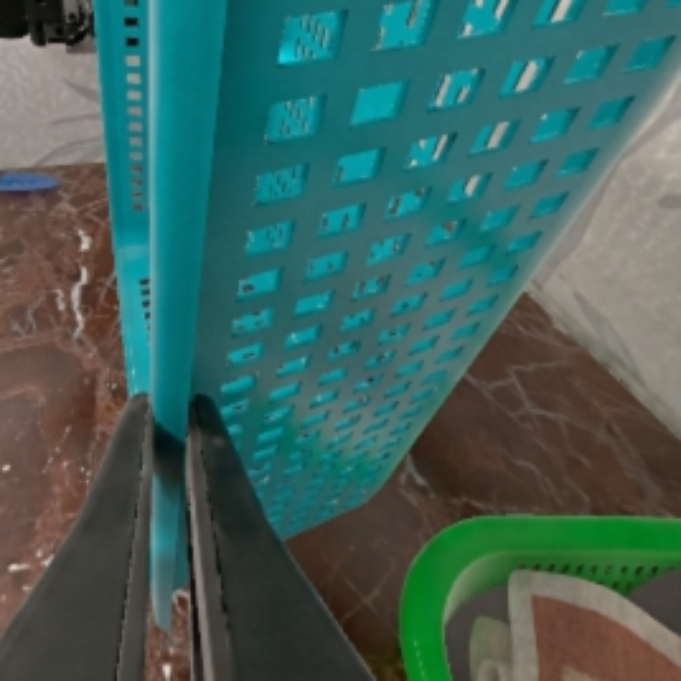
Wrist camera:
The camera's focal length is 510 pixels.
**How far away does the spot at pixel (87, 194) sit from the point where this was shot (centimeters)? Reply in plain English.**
The spot at pixel (87, 194) appears at a camera distance of 60.8 centimeters.

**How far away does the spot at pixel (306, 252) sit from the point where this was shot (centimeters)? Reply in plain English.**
The spot at pixel (306, 252) appears at a camera distance of 8.9 centimeters.

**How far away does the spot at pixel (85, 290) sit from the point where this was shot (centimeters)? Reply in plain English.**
The spot at pixel (85, 290) appears at a camera distance of 48.3 centimeters.

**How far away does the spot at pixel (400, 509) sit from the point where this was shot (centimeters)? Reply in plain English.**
The spot at pixel (400, 509) appears at a camera distance of 41.5 centimeters.

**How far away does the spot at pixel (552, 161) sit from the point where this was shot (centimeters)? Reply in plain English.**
The spot at pixel (552, 161) appears at a camera distance of 11.1 centimeters.

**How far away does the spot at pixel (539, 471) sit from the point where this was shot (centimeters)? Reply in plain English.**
The spot at pixel (539, 471) appears at a camera distance of 47.0 centimeters.

